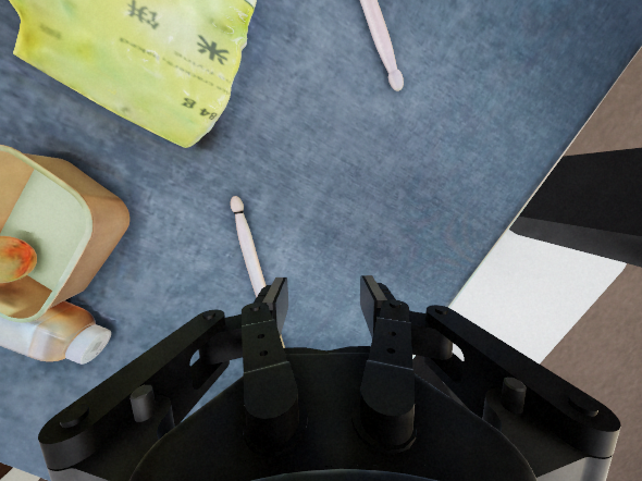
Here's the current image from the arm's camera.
Please estimate how far point (119, 286) lies from the wooden stick seen at (254, 272). Use inches.
7.0
Camera-wise, point (491, 407) or the orange red round fruit seen at (10, 263), which is closer?
point (491, 407)
What's the range from the camera to the wooden stick seen at (254, 272) in inches?
11.4
What is the depth value of point (119, 286) in inches?
12.1
